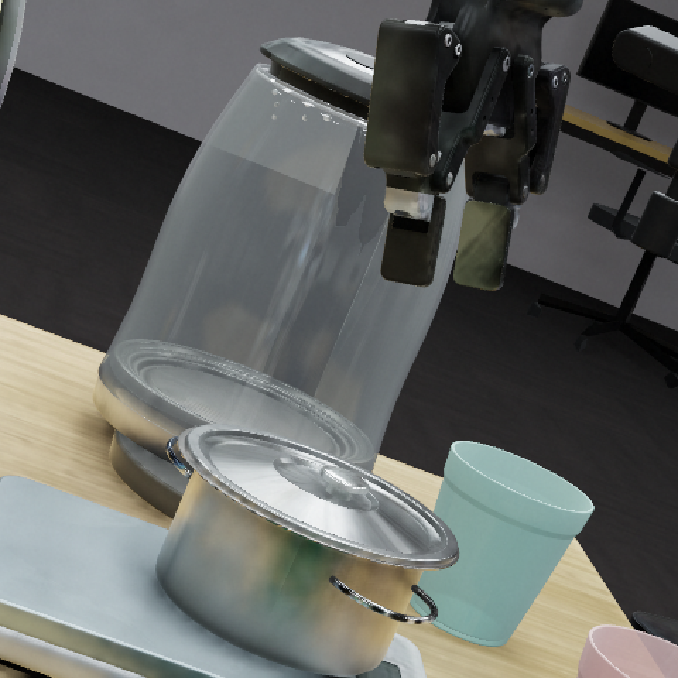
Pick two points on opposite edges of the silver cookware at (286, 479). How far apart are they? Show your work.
Real span ≈ 11.8 cm
Edges: (186, 435), (456, 555)
Span in pixels = √((456 − 186)² + (555 − 435)²) = 295 px
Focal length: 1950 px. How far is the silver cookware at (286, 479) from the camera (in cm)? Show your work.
Distance = focal length × real span / span in pixels = 1950 × 11.8 / 295 = 78.0 cm
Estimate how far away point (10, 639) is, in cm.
70.8
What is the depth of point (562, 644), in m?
1.017
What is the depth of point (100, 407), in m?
1.017
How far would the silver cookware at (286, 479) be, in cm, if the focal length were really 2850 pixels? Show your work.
Distance = focal length × real span / span in pixels = 2850 × 11.8 / 295 = 114.0 cm
